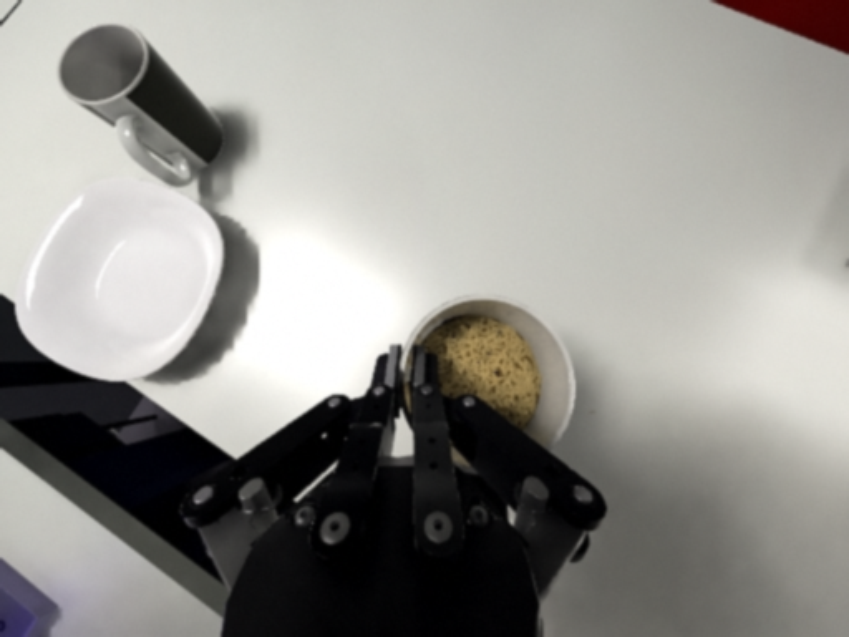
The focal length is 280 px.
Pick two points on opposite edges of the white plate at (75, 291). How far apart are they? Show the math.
Real span ≈ 20.9 cm
Opposite edges: (74, 371), (166, 187)
Apparent span = sqrt((166 - 74)^2 + (371 - 187)^2) = 206 px
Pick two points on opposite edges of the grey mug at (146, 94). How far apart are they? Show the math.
Real span ≈ 8.5 cm
Opposite edges: (114, 129), (172, 68)
Apparent span = sqrt((172 - 114)^2 + (129 - 68)^2) = 84 px
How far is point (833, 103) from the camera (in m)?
0.32
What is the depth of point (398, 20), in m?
0.37
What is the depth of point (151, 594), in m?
0.27
